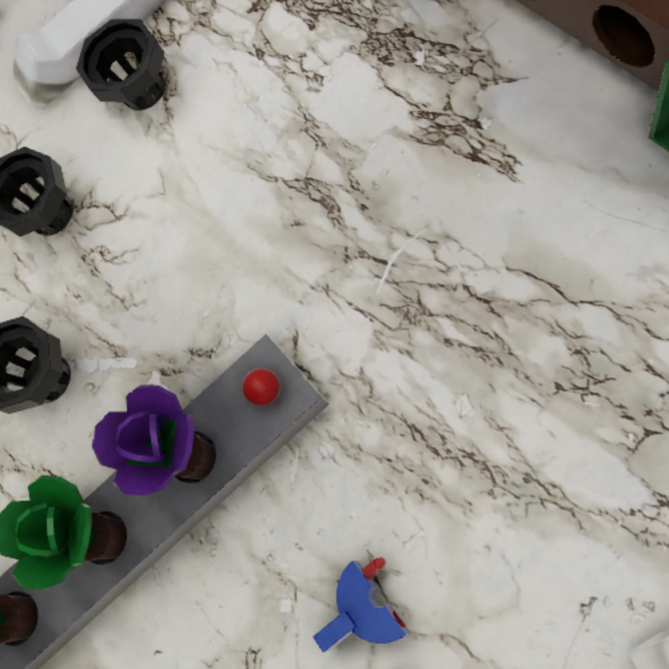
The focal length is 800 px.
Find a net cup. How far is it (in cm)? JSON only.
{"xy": [118, 34], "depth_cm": 45.8}
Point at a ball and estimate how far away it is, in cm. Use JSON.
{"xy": [257, 382], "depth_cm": 37.2}
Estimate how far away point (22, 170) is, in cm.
45.1
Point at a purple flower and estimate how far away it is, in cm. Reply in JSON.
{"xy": [135, 446], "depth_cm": 34.1}
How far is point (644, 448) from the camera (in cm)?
34.8
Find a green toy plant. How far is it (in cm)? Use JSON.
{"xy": [46, 529], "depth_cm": 34.7}
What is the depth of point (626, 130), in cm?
39.1
